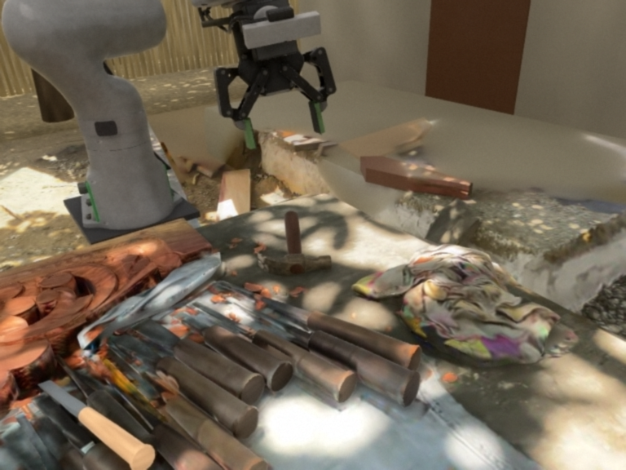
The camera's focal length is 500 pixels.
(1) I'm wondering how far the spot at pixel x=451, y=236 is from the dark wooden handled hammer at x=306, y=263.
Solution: The distance is about 1499mm.
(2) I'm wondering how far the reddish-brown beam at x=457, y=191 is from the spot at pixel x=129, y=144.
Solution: The distance is about 1753mm.
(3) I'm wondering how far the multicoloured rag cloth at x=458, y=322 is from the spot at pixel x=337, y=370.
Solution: The distance is about 169mm.
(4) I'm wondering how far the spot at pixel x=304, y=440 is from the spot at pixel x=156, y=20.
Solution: The distance is about 703mm.
